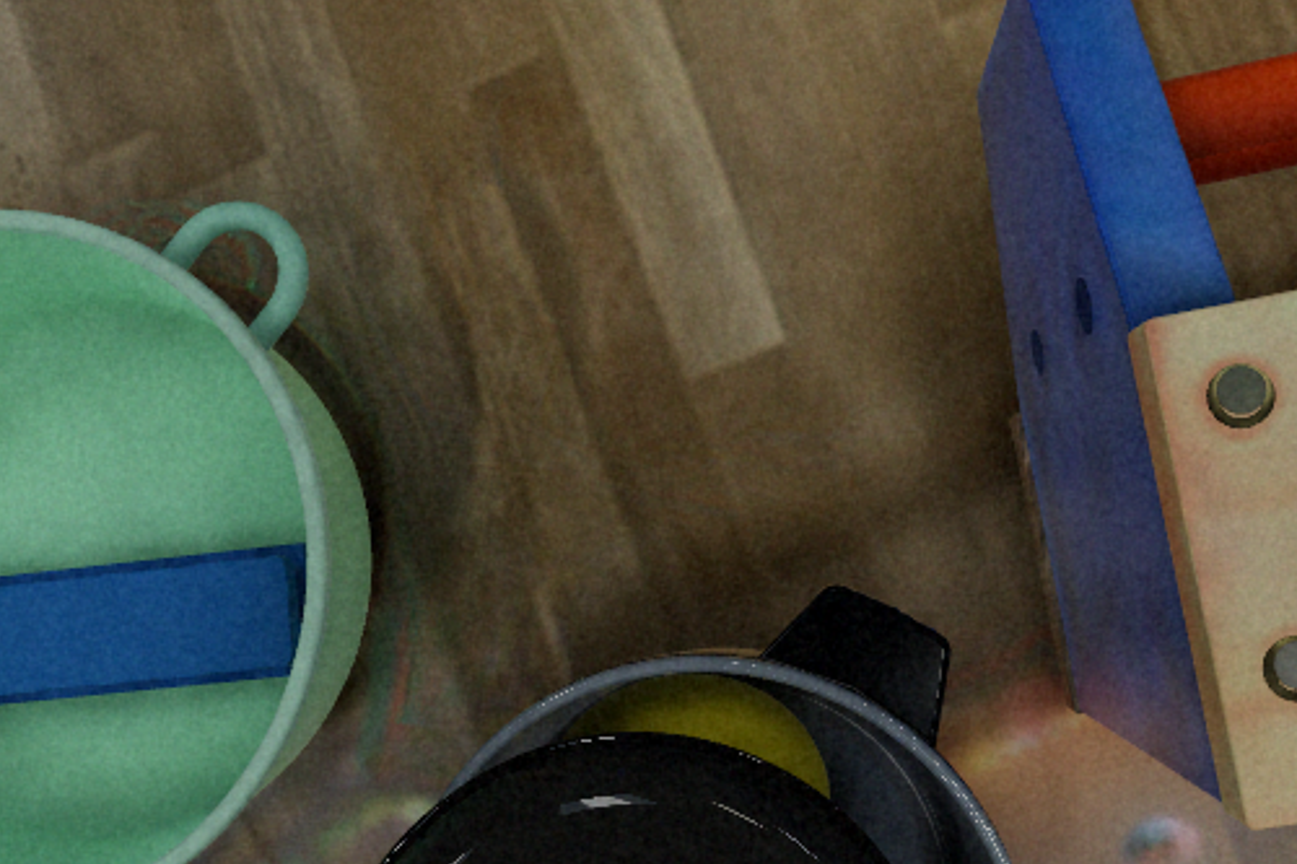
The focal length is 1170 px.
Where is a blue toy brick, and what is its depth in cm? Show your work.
Location: (97, 621)
Edge pixels: (119, 563), (132, 692)
Size in pixels = √((132 − 119)² + (692 − 563)²) = 130 px
Real size ≈ 3.2 cm
Depth = focal length × real size ÷ size in pixels = 1170 × 3.2 ÷ 130 = 28.8 cm
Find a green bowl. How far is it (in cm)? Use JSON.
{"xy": [133, 408], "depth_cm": 30.1}
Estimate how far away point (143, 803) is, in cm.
29.5
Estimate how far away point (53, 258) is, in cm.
26.6
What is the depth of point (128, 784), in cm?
29.7
